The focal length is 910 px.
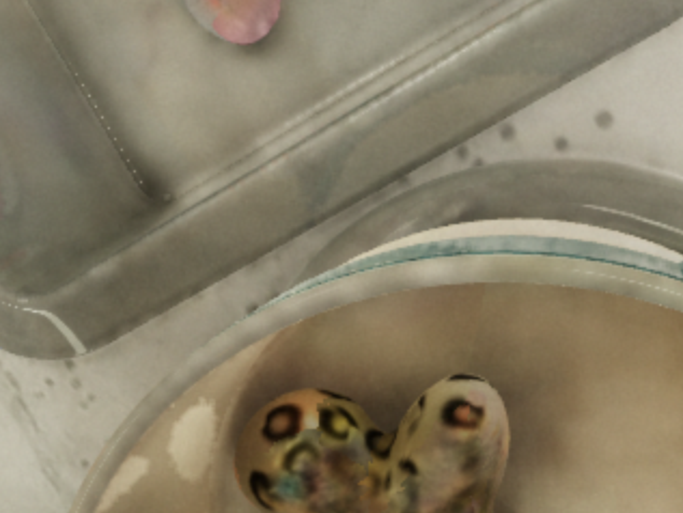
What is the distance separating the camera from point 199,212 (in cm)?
18.6

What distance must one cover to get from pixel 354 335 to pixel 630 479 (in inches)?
2.15

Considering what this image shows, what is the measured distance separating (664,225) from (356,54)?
0.110 m

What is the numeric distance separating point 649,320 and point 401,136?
0.057 m

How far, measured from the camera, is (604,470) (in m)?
0.157

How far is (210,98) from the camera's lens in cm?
25.2

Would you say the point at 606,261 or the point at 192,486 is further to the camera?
the point at 192,486

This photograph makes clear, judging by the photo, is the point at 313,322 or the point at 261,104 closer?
the point at 313,322

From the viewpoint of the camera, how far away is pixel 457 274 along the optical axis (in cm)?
9.8

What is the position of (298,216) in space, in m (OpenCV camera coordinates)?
(-0.009, -0.008, 0.183)

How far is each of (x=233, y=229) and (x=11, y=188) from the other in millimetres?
66

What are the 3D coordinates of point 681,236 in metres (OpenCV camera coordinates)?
(0.059, -0.004, 0.157)

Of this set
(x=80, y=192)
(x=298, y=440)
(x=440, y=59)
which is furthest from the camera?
(x=80, y=192)

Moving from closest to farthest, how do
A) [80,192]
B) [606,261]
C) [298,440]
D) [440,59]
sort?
[606,261]
[298,440]
[440,59]
[80,192]

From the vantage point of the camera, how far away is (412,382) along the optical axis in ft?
0.532

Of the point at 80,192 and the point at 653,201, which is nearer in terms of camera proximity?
the point at 653,201

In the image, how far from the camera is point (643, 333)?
15.1cm

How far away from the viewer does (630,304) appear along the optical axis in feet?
0.495

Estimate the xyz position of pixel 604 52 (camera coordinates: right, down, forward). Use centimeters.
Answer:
(4.7, -3.7, 16.5)

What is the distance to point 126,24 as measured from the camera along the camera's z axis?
0.833 feet

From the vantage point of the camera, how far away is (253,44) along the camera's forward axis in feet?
0.810

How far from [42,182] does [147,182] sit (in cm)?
3.7
